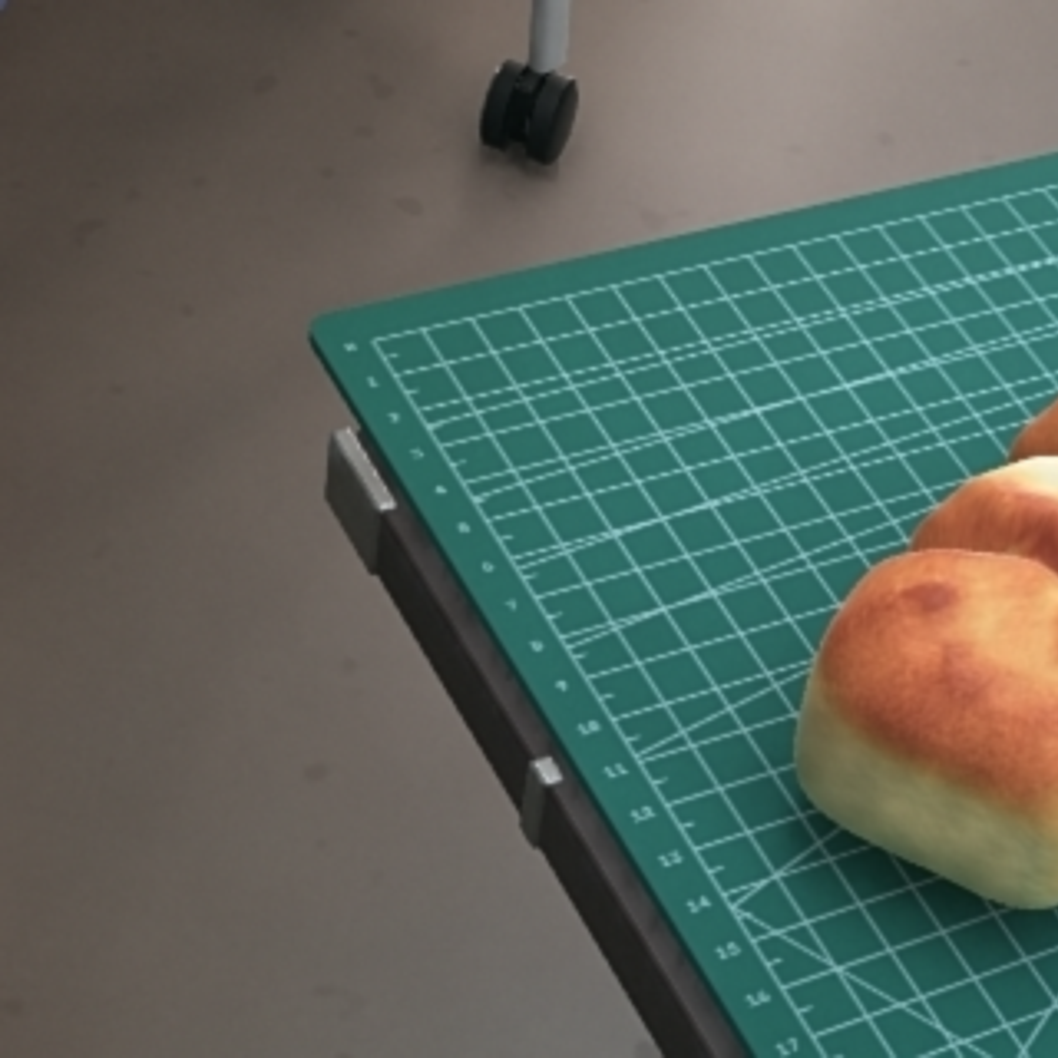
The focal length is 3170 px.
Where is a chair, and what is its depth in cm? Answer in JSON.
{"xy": [514, 107], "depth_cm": 184.3}
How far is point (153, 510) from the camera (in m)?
1.618
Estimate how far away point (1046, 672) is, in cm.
49.3
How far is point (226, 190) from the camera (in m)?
1.807
